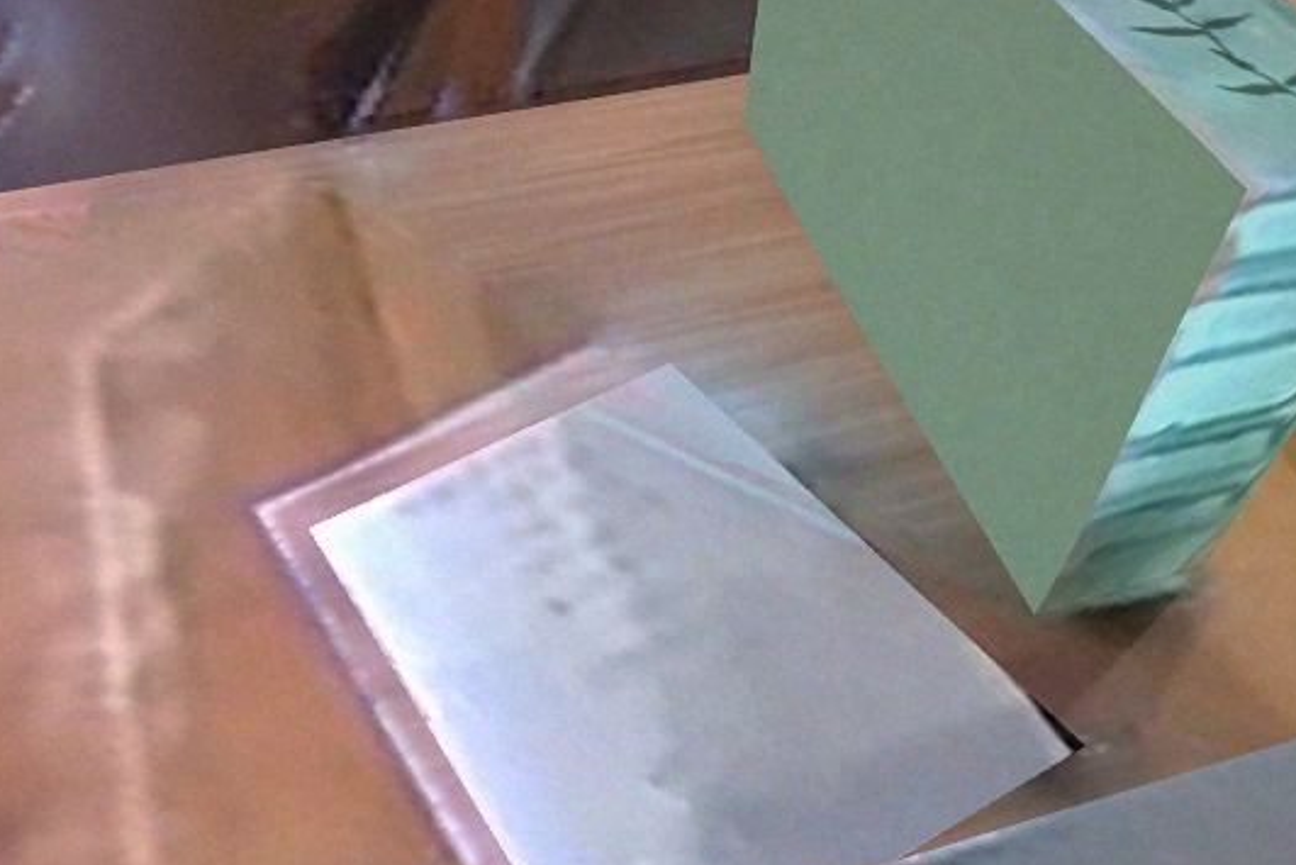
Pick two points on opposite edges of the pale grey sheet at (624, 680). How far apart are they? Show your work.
Physical size ≈ 13.8 cm
Edges: (460, 780), (861, 538)
Apparent size = √((861 − 460)² + (780 − 538)²) = 468 px
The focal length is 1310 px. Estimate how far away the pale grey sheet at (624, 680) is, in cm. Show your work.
Distance = focal length × physical size ÷ apparent size = 1310 × 13.8 ÷ 468 = 38.6 cm
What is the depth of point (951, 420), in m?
0.41
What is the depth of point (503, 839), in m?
0.33
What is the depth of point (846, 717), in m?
0.36
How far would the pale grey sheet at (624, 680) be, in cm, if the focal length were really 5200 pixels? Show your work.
Distance = focal length × physical size ÷ apparent size = 5200 × 13.8 ÷ 468 = 153.3 cm
